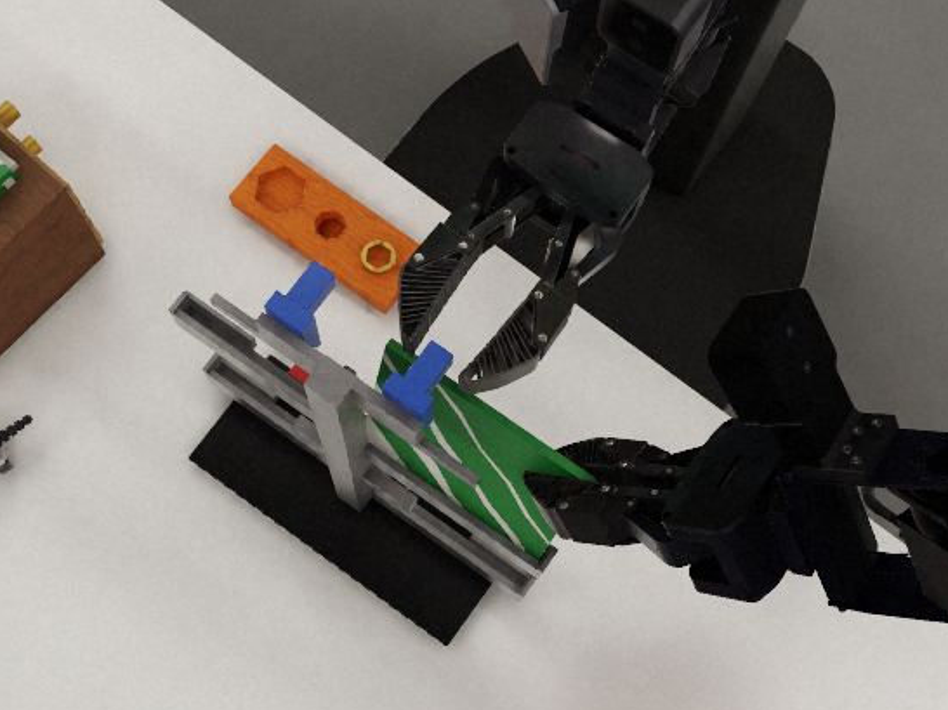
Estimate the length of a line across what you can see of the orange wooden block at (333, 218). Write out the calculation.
Physical size ≈ 6.8 cm
Edge pixels: (305, 258), (350, 196)
Size in the image = sqrt((350 - 305)^2 + (258 - 196)^2) = 77 px
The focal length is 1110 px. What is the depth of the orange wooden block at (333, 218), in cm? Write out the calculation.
Depth = focal length * physical size / size in the image = 1110 * 6.8 / 77 = 98.0 cm
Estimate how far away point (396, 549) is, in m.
0.917
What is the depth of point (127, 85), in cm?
103.3
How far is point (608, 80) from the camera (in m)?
0.626
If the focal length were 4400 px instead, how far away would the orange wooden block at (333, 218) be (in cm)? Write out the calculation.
Depth = focal length * physical size / size in the image = 4400 * 6.8 / 77 = 388.6 cm
